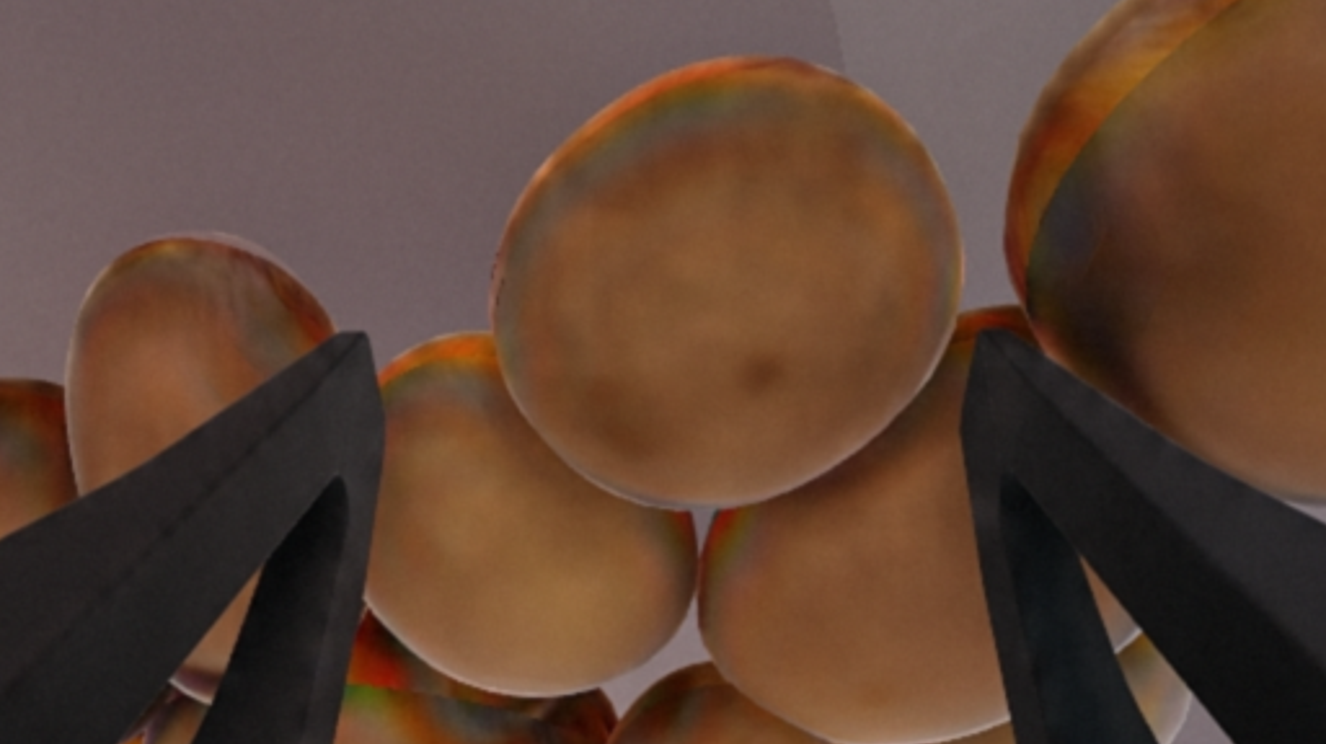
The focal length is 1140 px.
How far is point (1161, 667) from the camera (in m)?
0.17
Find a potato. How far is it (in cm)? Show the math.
Pixel: (745, 313)
Edge pixels: (532, 428), (919, 137)
Apparent size = sqrt((919 - 532)**2 + (428 - 137)**2) = 484 px
Actual size ~ 5.3 cm
Distance = focal length * actual size / apparent size = 1140 * 5.3 / 484 = 12.5 cm
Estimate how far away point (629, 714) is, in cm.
17.5
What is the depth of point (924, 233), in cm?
12.1
